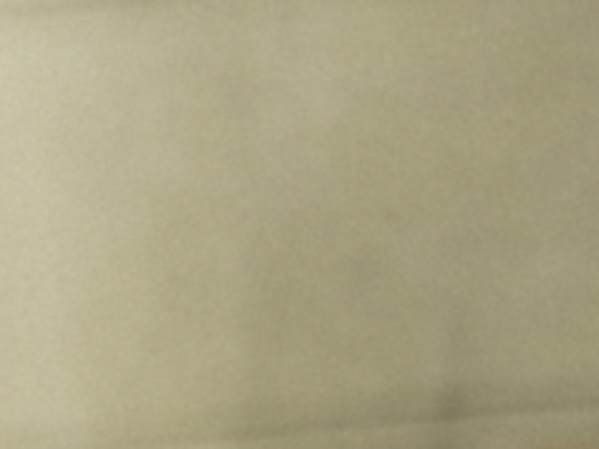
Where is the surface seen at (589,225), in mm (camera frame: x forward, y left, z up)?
(149, -25, 0)

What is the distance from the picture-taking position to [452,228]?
0.150 m

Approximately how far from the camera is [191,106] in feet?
0.486

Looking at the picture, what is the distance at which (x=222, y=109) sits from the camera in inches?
5.83

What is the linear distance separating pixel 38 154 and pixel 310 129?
2.3 centimetres

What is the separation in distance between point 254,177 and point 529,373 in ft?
0.097

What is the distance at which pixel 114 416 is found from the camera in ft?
0.506

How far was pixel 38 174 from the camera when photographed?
0.492 feet

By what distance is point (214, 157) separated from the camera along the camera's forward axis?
0.489 ft

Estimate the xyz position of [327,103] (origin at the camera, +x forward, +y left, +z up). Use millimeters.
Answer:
(148, -2, 10)

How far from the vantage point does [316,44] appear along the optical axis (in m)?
0.147

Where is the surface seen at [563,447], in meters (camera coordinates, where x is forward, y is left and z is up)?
(0.153, -0.023, -0.020)

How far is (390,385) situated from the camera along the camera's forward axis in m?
0.153

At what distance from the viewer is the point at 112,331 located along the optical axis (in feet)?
0.501
